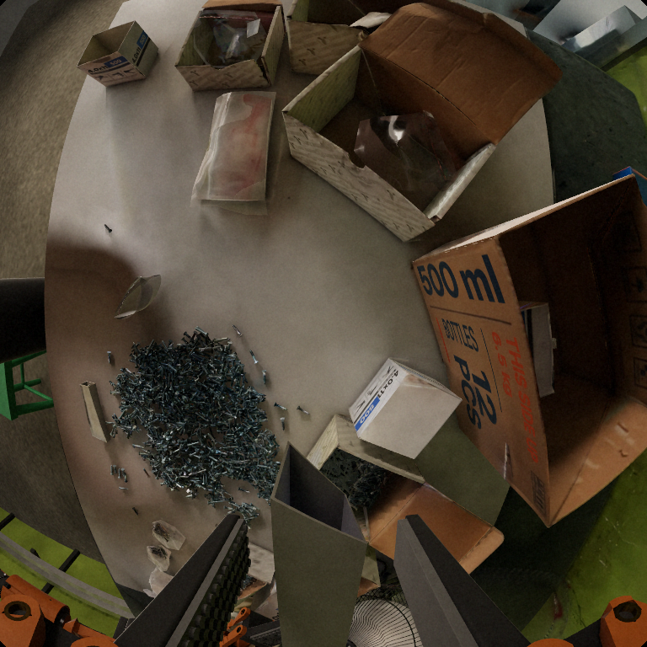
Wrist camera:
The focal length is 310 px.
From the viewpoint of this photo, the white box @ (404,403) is 335mm away.
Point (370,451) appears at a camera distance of 361mm.
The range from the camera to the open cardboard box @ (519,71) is 232mm.
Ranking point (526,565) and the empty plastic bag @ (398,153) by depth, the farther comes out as point (526,565).
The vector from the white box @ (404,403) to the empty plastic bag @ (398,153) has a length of 291mm.
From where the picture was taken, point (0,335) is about 315mm away.
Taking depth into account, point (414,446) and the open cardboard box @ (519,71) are 476mm apart.
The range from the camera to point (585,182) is 386mm.
